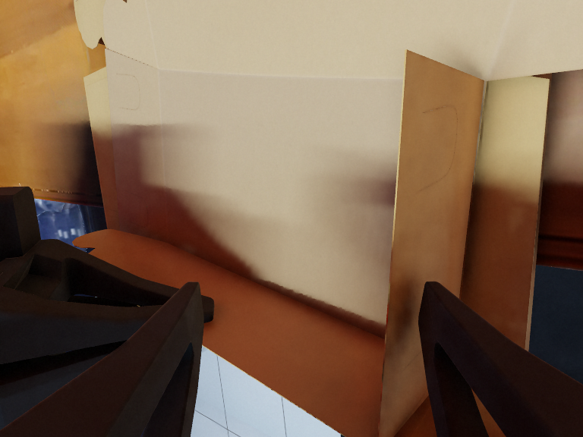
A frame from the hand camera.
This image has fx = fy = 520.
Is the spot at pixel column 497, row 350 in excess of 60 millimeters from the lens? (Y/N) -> Y
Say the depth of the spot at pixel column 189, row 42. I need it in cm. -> 23.1 centimeters
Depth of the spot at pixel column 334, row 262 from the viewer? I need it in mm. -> 199 millimeters
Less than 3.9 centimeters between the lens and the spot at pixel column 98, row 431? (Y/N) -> N
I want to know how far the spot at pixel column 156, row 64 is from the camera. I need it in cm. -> 25.3 centimeters
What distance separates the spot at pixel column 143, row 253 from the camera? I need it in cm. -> 27.1 centimeters
